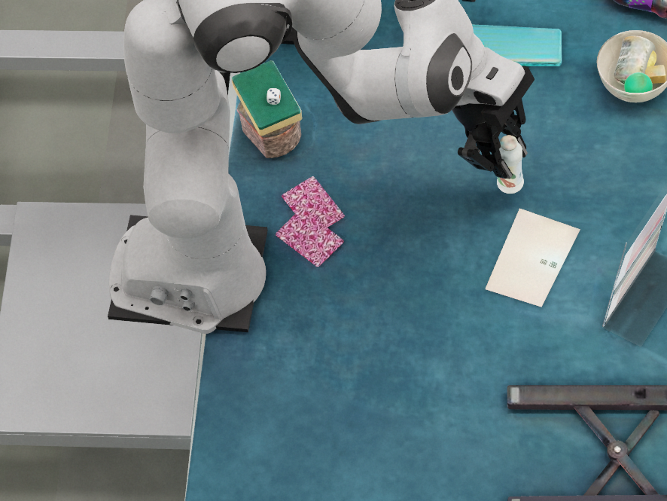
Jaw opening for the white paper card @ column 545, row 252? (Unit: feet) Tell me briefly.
The white paper card @ column 545, row 252: about 0.3 ft.

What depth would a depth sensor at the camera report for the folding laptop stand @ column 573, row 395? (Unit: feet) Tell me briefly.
12.0 ft or so.

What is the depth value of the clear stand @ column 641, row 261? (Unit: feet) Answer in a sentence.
That's 12.2 ft.

